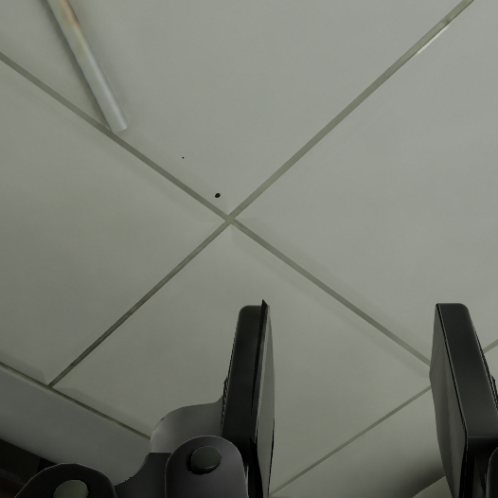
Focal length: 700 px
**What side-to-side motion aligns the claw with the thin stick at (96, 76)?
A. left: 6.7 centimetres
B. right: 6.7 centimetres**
A.

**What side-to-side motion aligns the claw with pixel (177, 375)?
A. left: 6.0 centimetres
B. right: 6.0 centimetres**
A.

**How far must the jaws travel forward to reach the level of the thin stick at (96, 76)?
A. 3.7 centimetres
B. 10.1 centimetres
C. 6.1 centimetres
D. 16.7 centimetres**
C.

